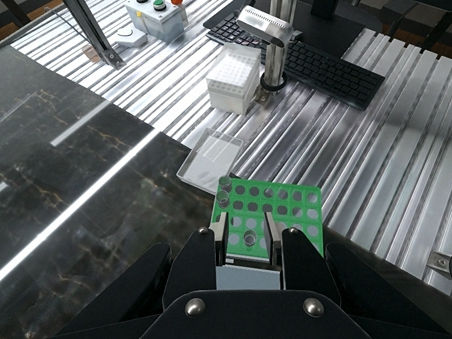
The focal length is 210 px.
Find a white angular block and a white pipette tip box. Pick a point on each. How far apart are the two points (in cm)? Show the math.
White angular block: pixel (126, 36), depth ~ 56.9 cm
White pipette tip box: pixel (239, 74), depth ~ 40.9 cm
Gap in the image plane ~ 34.7 cm
Depth gap = 56.9 - 40.9 = 16.0 cm
Total distance = sqrt(gap in the image plane**2 + depth gap**2) = sqrt(34.7**2 + 16.0**2) = 38.2 cm
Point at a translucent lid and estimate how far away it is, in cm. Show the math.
Position in the image: (206, 154)
Edge pixels: (195, 186), (227, 135)
Size in the image = sqrt((227 - 195)**2 + (186 - 135)**2) = 60 px
Real size ~ 11.9 cm
Depth = focal length * real size / size in the image = 210 * 11.9 / 60 = 41.6 cm
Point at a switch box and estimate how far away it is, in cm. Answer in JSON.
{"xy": [154, 19], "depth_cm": 52.9}
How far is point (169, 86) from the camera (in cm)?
51.1
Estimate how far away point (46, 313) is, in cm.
31.6
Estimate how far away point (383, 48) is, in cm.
57.1
